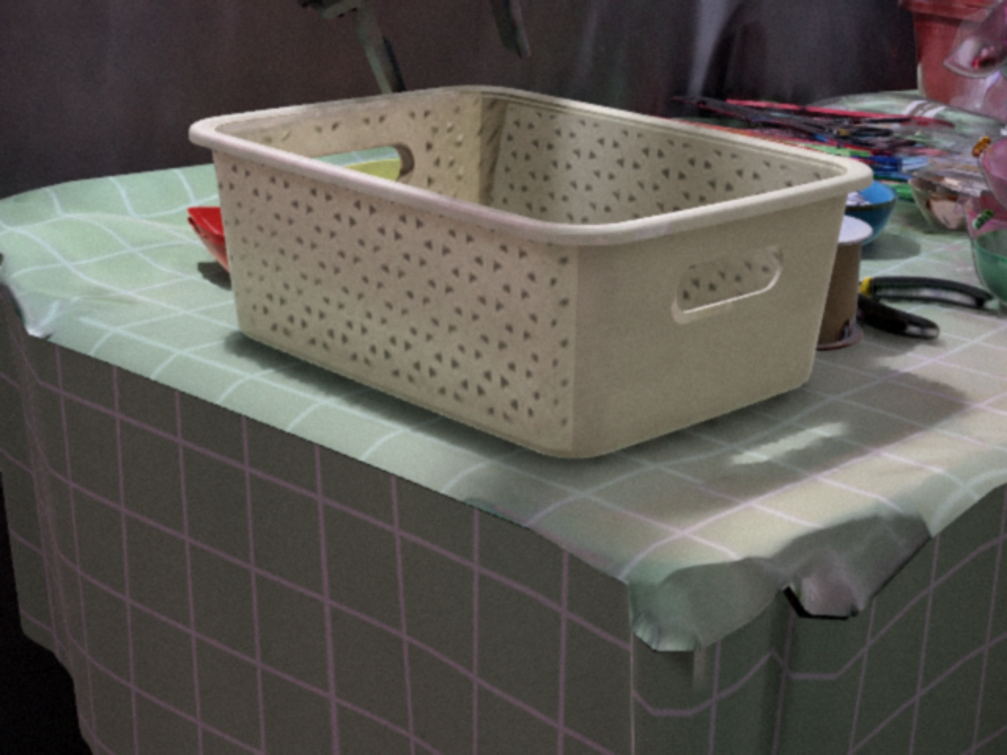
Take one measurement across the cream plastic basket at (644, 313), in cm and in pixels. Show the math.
True span: about 28.3 cm
Edge pixels: (220, 207), (819, 330)
Apparent span = sqrt((819 - 220)^2 + (330 - 207)^2) = 611 px
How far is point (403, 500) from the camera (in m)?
0.728
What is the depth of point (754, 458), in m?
0.737
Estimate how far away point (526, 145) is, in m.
0.948
